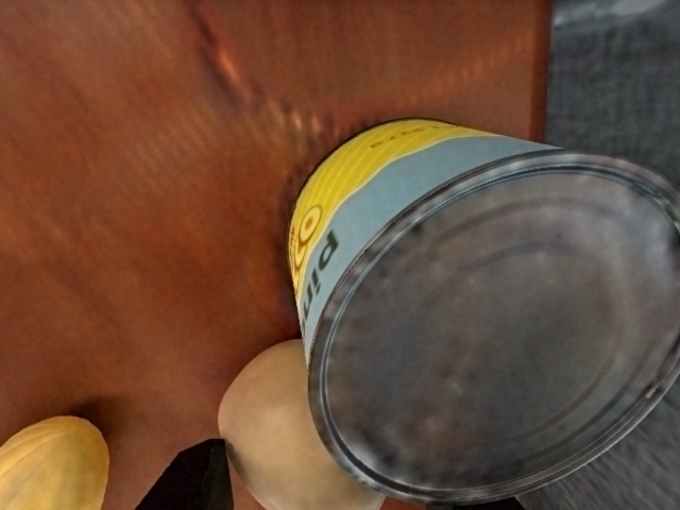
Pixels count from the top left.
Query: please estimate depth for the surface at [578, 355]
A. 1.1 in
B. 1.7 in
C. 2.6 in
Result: C
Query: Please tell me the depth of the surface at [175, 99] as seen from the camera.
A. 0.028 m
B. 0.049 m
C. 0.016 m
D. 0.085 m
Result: D
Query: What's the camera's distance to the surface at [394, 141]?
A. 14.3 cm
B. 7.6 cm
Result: B
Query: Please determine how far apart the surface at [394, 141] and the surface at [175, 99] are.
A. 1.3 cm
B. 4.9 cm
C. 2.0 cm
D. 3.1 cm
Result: B
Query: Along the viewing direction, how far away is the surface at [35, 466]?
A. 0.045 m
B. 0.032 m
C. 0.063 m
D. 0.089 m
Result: D
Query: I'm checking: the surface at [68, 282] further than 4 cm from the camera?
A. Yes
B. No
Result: A
